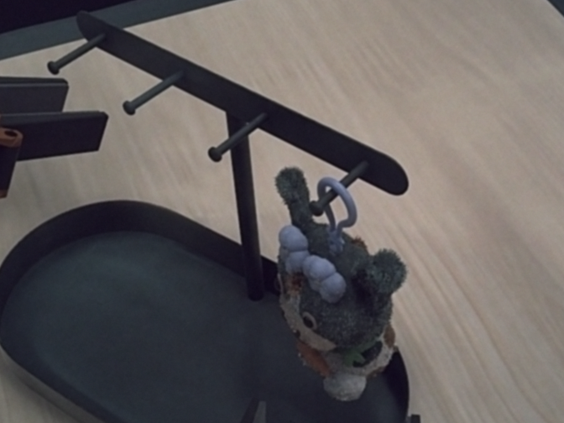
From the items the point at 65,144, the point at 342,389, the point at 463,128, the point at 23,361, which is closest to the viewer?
the point at 65,144

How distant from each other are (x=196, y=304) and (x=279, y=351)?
7.0 centimetres

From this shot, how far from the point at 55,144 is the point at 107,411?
208mm

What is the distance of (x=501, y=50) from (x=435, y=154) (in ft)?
0.474

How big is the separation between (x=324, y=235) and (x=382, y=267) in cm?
5.7

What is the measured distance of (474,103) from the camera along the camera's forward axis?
2.705 feet

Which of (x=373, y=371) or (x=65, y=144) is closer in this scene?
(x=65, y=144)

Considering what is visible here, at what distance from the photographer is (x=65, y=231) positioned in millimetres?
728

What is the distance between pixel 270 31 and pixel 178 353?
35.1cm

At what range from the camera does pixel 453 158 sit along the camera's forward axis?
78.2cm

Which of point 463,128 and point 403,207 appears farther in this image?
point 463,128

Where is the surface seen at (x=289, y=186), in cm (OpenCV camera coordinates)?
(0.4, -1.3, 53.6)

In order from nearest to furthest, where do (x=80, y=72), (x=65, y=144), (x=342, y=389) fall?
1. (x=65, y=144)
2. (x=342, y=389)
3. (x=80, y=72)

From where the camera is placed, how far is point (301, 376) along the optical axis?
0.651m

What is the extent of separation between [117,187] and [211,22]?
0.215 metres

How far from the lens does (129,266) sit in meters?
0.720

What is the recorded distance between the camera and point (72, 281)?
2.339 feet

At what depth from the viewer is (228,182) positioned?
2.542 feet

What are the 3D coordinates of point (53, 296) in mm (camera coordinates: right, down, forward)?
(-158, 59, 704)

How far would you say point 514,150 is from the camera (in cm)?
78.5

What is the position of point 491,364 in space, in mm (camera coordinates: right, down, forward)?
(135, 99, 652)

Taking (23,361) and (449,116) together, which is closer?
(23,361)

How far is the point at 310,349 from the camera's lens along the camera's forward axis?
573 mm
